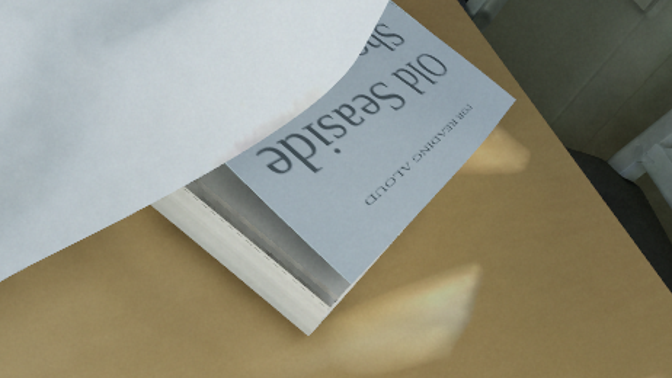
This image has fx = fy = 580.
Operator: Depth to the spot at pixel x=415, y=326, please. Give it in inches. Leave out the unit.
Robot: 6.5
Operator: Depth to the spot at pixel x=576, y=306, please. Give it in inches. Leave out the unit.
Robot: 7.5
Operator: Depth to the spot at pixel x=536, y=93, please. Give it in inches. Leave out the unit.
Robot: 43.6
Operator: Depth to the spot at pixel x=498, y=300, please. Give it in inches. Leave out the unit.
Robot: 7.1
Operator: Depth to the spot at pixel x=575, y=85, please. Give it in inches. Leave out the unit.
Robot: 40.2
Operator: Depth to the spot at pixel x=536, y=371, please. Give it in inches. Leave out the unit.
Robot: 6.6
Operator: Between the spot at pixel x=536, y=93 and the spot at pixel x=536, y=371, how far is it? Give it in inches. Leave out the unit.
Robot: 40.5
